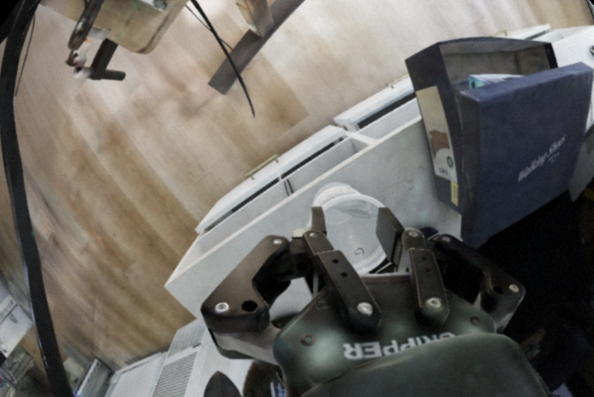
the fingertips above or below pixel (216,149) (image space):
below
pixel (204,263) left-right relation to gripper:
left
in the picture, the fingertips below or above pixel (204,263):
above
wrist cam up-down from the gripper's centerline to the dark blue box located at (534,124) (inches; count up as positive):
3.7
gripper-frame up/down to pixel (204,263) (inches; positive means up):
-8.6
